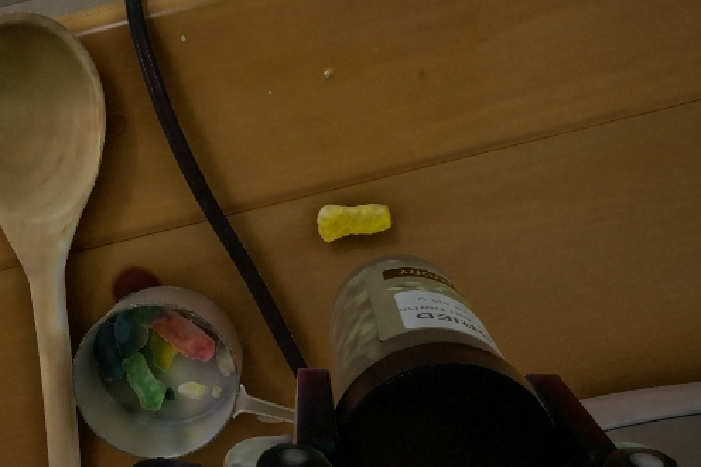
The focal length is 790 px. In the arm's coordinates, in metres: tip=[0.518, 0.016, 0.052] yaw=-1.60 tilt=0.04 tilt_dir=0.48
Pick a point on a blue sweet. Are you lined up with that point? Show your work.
Blue sweet: pixel (112, 364)
Where the gripper would land: (396, 330)
Gap right in the picture: about -0.102 m
Gap up in the picture: about -0.042 m
Picture right, in the arm's axes = (cos(yaw), sin(yaw)) = (cos(-1.60), sin(-1.60)) = (-0.029, -1.000)
Picture up, in the arm's axes = (-sin(yaw), cos(yaw)) = (1.000, -0.029)
Move = gap right * picture right + gap up * picture up = -0.102 * (-0.029, -1.000) + (-0.042) * (1.000, -0.029) = (-0.039, 0.103) m
New position = tip + move = (0.518, 0.016) + (-0.039, 0.103) = (0.479, 0.119) m
Length of the move = sqrt((-0.039)^2 + 0.103^2) = 0.110 m
Lined up (within 0.02 m)? 0.110 >= 0.02, so no
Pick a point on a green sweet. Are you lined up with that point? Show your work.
Green sweet: pixel (132, 367)
Where the gripper would land: (396, 330)
Gap right in the picture: about -0.094 m
Gap up in the picture: about -0.043 m
Picture right, in the arm's axes = (cos(yaw), sin(yaw)) = (cos(-1.60), sin(-1.60)) = (-0.029, -1.000)
Picture up, in the arm's axes = (-sin(yaw), cos(yaw)) = (1.000, -0.029)
Move = gap right * picture right + gap up * picture up = -0.094 * (-0.029, -1.000) + (-0.043) * (1.000, -0.029) = (-0.040, 0.095) m
New position = tip + move = (0.518, 0.016) + (-0.040, 0.095) = (0.478, 0.111) m
Length of the move = sqrt((-0.040)^2 + 0.095^2) = 0.103 m
Lined up (within 0.02 m)? 0.103 >= 0.02, so no
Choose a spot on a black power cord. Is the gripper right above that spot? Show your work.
Black power cord: pixel (133, 21)
Where the gripper would land: (396, 330)
Gap right in the picture: about -0.092 m
Gap up in the picture: about 0.088 m
Picture right, in the arm's axes = (cos(yaw), sin(yaw)) = (cos(-1.60), sin(-1.60)) = (-0.029, -1.000)
Picture up, in the arm's axes = (-sin(yaw), cos(yaw)) = (1.000, -0.029)
Move = gap right * picture right + gap up * picture up = -0.092 * (-0.029, -1.000) + 0.088 * (1.000, -0.029) = (0.091, 0.089) m
New position = tip + move = (0.518, 0.016) + (0.091, 0.089) = (0.609, 0.105) m
Length of the move = sqrt(0.091^2 + 0.089^2) = 0.127 m
Lined up (within 0.02 m)? 0.127 >= 0.02, so no
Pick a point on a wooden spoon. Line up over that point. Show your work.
Wooden spoon: pixel (10, 102)
Where the gripper would land: (396, 330)
Gap right in the picture: about -0.137 m
Gap up in the picture: about 0.058 m
Picture right, in the arm's axes = (cos(yaw), sin(yaw)) = (cos(-1.60), sin(-1.60)) = (-0.029, -1.000)
Picture up, in the arm's axes = (-sin(yaw), cos(yaw)) = (1.000, -0.029)
Move = gap right * picture right + gap up * picture up = -0.137 * (-0.029, -1.000) + 0.058 * (1.000, -0.029) = (0.062, 0.135) m
New position = tip + move = (0.518, 0.016) + (0.062, 0.135) = (0.580, 0.151) m
Length of the move = sqrt(0.062^2 + 0.135^2) = 0.149 m
Lined up already (within 0.02 m)? 0.149 >= 0.02, so no
